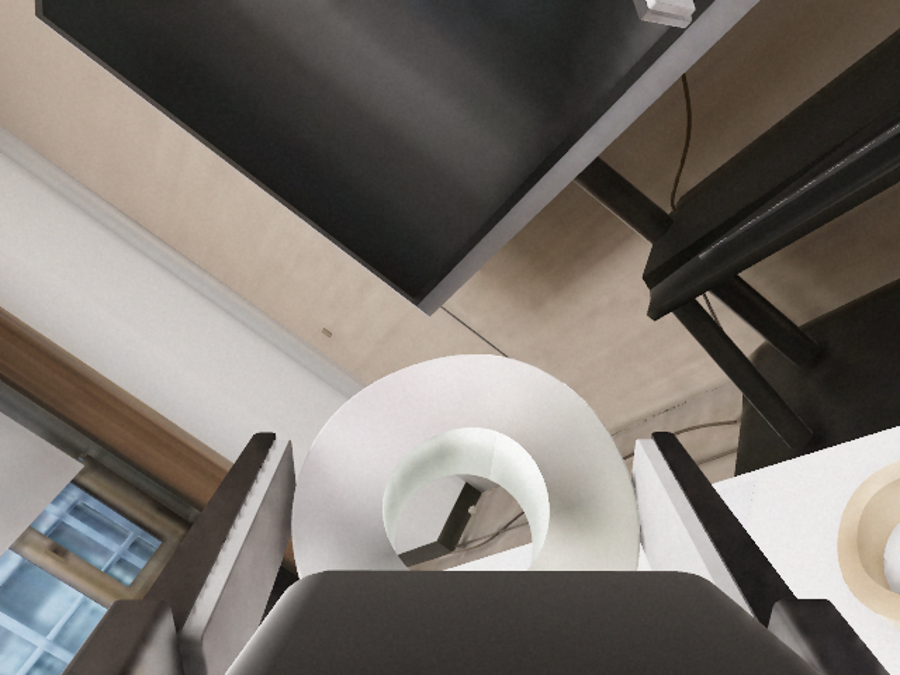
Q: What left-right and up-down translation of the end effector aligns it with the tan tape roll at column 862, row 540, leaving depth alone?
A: 23.6 cm right, 17.3 cm down
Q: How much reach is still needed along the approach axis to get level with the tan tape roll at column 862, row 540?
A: 19.0 cm
